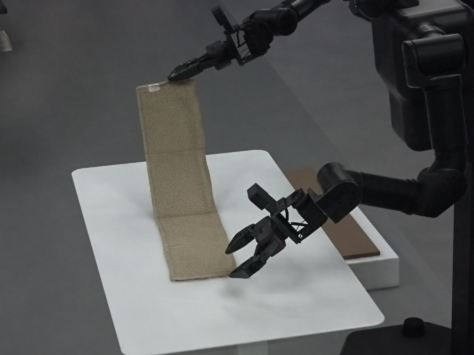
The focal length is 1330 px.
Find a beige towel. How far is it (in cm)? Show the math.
Location: (187, 187)
Opposite edges: (150, 188), (210, 175)
Span in pixels = √((210 - 150)² + (188 - 175)²) = 61 px
Real span ≈ 16.8 cm
Distance = focal length × real span / span in pixels = 1330 × 16.8 / 61 = 366.3 cm
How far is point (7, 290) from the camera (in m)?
4.997
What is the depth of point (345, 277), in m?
3.180
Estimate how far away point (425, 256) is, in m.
5.128
